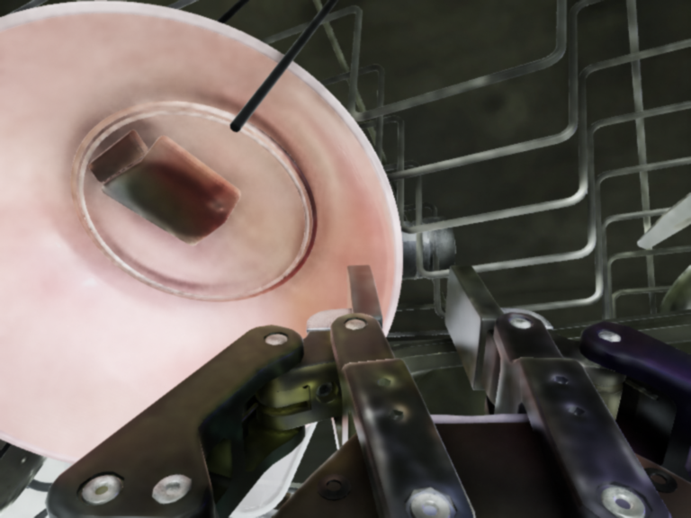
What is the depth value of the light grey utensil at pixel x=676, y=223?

20.7cm

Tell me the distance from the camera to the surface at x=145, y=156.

16.0cm

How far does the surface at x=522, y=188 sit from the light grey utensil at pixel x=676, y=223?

8.8cm

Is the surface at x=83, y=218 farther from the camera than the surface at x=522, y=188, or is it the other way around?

The surface at x=522, y=188

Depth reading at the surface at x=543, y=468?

8.3cm

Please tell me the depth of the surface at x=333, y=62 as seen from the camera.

26.3cm

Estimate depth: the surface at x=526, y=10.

22.3cm

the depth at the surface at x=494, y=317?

13.1cm

